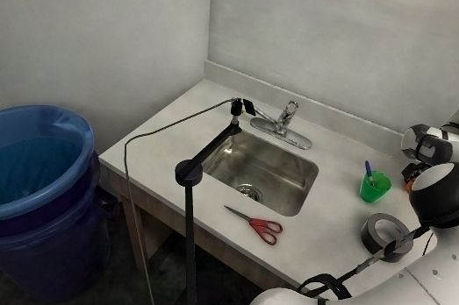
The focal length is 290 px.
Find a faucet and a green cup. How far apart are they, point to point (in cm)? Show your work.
Faucet: at (268, 128), depth: about 113.4 cm
Green cup: at (381, 188), depth: about 92.2 cm
Offset in the image plane: about 36.7 cm
Depth offset = 113.4 - 92.2 = 21.2 cm
Total distance = sqrt(offset in the image plane^2 + depth offset^2) = sqrt(36.7^2 + 21.2^2) = 42.4 cm
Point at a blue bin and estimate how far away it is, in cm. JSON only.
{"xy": [8, 183], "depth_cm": 130.8}
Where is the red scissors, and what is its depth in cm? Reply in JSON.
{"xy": [256, 227], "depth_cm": 81.4}
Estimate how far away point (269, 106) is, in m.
1.277
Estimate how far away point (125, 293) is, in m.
1.447
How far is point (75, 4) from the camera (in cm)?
108.5
